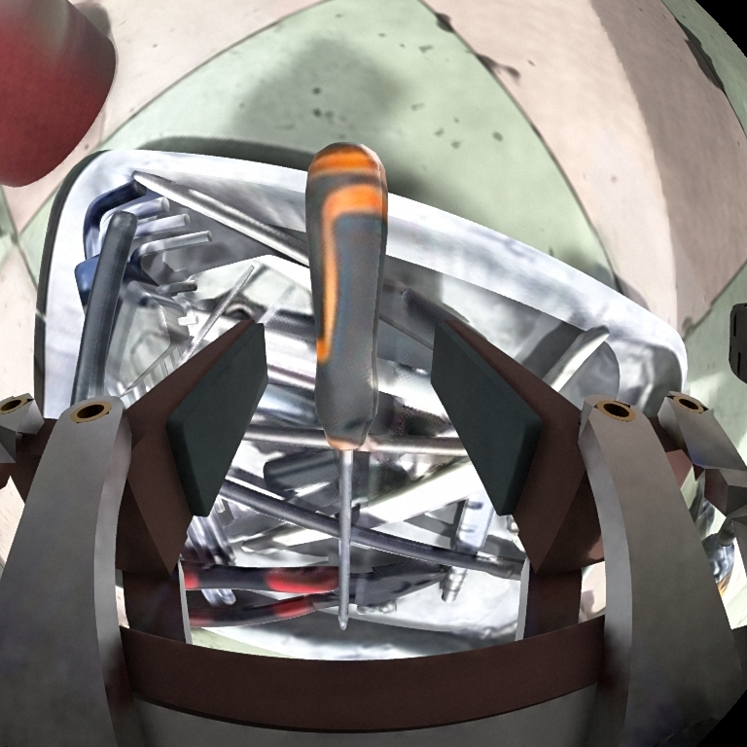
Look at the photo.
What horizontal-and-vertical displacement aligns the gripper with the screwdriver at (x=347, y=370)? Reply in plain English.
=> Shift it 0.000 m to the left and 0.009 m down.
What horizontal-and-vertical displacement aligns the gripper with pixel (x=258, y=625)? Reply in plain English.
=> Shift it 0.053 m to the left and 0.182 m down.
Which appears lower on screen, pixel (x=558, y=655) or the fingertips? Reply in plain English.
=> Pixel (x=558, y=655) is lower in the picture.
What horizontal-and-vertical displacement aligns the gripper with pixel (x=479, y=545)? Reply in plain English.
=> Shift it 0.074 m to the right and 0.117 m down.
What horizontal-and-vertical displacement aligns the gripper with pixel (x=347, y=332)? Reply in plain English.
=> Shift it 0.001 m to the left and 0.004 m up.
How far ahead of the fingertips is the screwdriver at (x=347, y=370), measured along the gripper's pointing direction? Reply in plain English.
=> Roughly 0.006 m.
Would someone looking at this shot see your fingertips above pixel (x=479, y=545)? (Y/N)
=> Y.
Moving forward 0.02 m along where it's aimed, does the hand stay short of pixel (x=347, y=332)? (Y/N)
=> N
